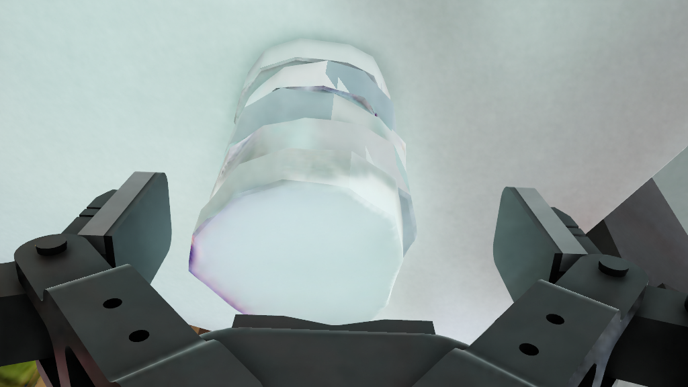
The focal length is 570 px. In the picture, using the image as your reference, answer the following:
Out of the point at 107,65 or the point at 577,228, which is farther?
the point at 107,65

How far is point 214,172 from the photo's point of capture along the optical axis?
0.338 metres

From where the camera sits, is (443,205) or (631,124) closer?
(631,124)

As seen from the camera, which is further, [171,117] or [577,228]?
[171,117]

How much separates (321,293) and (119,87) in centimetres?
16.6

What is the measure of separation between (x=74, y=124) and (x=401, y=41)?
0.616 feet

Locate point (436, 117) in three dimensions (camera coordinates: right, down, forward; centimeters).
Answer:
(5.0, -4.1, 30.8)

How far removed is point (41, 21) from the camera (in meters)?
0.283

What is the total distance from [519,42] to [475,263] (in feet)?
0.504

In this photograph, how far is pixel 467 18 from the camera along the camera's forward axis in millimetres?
273

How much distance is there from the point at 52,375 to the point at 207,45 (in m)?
0.216

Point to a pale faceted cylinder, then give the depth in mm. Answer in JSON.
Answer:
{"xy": [363, 91], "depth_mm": 251}

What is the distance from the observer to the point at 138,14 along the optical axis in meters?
0.279

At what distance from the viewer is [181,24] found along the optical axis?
0.281 metres

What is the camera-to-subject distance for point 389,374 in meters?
0.077

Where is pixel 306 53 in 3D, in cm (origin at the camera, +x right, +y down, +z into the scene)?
(-1.8, -6.6, 26.9)

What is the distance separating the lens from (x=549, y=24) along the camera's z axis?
27.3 cm

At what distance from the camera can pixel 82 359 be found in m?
0.073
